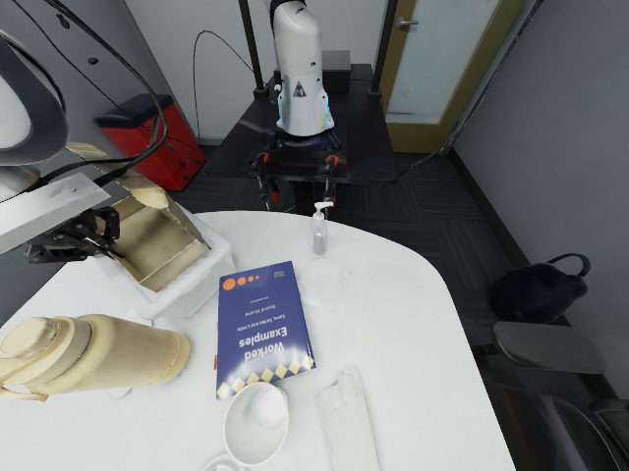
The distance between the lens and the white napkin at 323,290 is 481 mm.
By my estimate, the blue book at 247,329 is 391 mm from the camera.
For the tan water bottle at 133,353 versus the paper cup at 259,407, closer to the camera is the tan water bottle.
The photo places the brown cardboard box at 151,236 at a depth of 432 mm.
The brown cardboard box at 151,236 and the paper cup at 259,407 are 433 mm apart.
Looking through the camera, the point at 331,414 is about 338 mm away.
